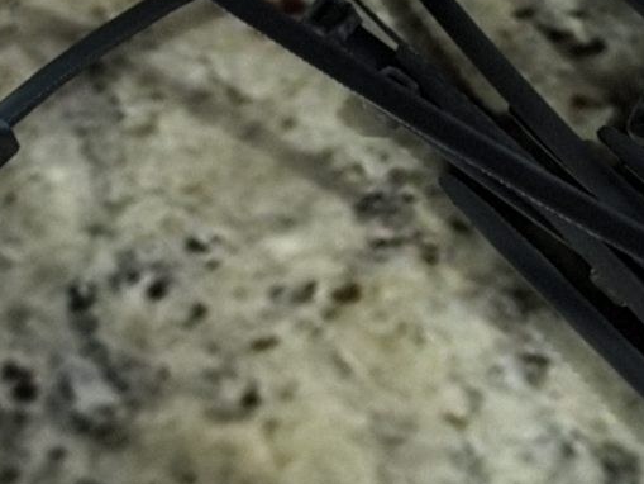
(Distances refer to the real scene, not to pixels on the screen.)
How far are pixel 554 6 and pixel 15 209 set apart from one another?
0.092 m

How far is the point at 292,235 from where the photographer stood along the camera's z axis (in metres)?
0.310

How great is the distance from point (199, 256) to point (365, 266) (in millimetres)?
25

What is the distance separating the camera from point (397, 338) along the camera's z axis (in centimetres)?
30.1

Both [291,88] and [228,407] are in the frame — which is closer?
[228,407]

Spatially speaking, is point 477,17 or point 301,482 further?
point 477,17

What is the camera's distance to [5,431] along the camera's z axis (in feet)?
0.969

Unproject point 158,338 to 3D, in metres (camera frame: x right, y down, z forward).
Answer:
(-0.024, 0.014, 0.302)

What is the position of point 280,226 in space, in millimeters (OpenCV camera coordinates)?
(-6, -2, 311)

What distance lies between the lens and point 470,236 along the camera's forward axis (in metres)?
0.309

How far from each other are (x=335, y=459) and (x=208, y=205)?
0.046 m

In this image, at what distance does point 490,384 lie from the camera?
29.7 centimetres

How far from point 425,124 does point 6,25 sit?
0.257ft

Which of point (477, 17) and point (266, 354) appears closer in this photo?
point (266, 354)

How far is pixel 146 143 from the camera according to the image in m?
0.319

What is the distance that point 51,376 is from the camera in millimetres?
300

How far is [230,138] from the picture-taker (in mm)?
319
